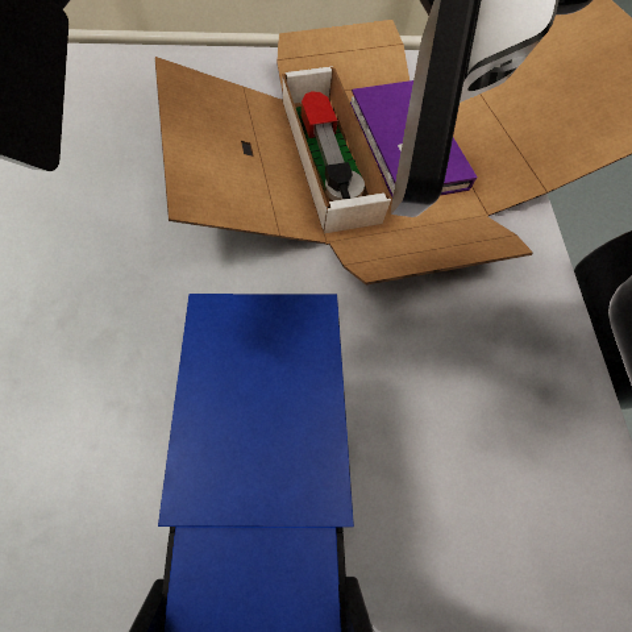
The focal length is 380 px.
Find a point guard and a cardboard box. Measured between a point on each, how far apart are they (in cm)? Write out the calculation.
Point guard: pixel (311, 108), depth ~ 38.4 cm
Cardboard box: pixel (368, 207), depth ~ 32.3 cm
Difference in the image plane ~ 12.5 cm
Depth difference = 38.4 - 32.3 = 6.1 cm
Total distance = sqrt(difference in the image plane**2 + depth difference**2) = sqrt(12.5**2 + 6.1**2) = 13.9 cm
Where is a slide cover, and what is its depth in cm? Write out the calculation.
Position in the image: (238, 424)
Edge pixels: (166, 462), (348, 462)
Span in pixels = 348 - 166 = 182 px
True span ~ 7.1 cm
Distance = focal length * true span / span in pixels = 380 * 7.1 / 182 = 14.8 cm
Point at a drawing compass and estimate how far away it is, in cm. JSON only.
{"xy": [331, 152], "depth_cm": 36.3}
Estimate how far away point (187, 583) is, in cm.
12.9
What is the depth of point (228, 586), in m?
0.129
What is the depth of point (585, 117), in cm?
34.8
